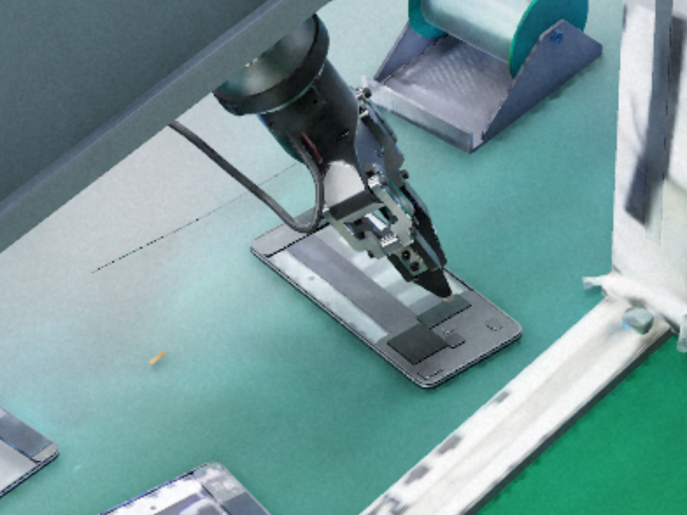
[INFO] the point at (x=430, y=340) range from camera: 2.19 m
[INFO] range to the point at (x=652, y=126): 2.14 m
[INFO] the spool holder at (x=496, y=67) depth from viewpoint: 2.38 m
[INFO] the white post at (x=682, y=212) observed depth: 2.16 m
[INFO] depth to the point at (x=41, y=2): 1.62 m
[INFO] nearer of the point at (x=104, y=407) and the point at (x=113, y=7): the point at (x=113, y=7)
